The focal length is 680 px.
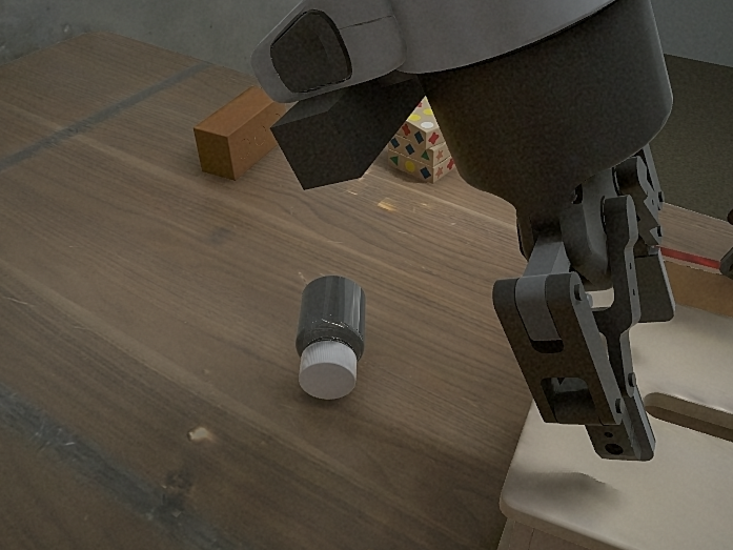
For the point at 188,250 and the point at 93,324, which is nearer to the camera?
the point at 93,324

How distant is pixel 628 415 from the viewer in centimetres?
24.7

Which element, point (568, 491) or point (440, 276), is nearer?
point (568, 491)

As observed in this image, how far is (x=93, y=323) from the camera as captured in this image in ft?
1.70

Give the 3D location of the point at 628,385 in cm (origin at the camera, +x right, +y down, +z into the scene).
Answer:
(9.0, 3.8, 23.3)

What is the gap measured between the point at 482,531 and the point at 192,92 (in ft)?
2.05

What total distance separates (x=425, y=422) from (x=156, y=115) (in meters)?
0.51

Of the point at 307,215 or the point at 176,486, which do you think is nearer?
the point at 176,486

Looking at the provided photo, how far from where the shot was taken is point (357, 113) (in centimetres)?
23.0

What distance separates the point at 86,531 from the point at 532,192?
1.059 ft

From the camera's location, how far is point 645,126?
8.02 inches

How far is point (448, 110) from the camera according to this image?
21.4cm

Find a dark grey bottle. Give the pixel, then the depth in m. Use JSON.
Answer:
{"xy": [327, 314], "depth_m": 0.452}

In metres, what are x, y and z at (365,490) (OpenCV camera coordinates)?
(-0.001, 0.127, 0.405)

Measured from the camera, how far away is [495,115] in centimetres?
20.2

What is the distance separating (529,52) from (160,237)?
1.540ft

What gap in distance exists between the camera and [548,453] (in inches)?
11.43

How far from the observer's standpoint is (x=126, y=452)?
1.409 ft
